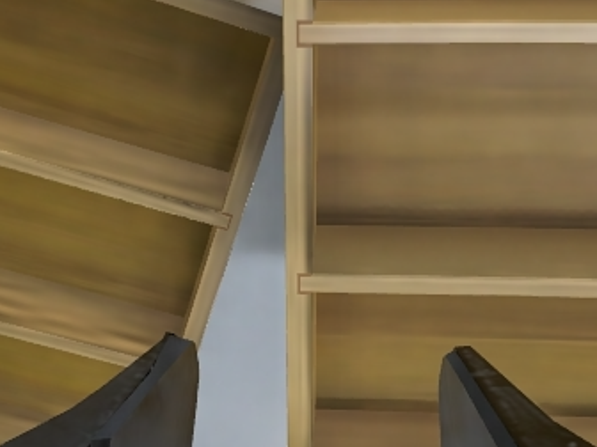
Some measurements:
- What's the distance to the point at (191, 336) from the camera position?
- approx. 30.5 cm
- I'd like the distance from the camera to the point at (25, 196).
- approx. 31.8 cm
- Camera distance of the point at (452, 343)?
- approx. 27.2 cm
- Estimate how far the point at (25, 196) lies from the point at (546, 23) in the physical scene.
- approx. 20.4 cm
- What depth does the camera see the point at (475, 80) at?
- approx. 23.8 cm
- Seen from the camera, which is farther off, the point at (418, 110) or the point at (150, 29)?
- the point at (150, 29)
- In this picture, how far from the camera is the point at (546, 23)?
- approx. 19.8 cm
